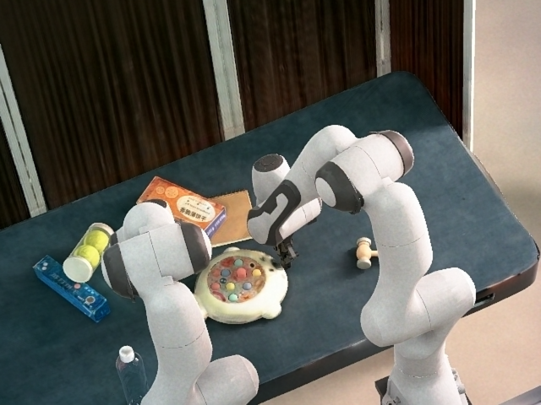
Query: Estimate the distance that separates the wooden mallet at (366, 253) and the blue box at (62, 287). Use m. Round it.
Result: 0.7 meters
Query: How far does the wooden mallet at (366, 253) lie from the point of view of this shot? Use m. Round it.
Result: 4.2 meters
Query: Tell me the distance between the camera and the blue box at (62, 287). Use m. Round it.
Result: 4.2 meters
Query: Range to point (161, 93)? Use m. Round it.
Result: 4.7 meters
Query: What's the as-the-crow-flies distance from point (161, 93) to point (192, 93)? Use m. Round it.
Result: 0.1 meters
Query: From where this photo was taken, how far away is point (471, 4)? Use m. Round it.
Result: 4.1 meters
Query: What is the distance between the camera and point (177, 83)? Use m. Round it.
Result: 4.7 meters
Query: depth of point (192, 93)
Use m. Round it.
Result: 4.8 meters
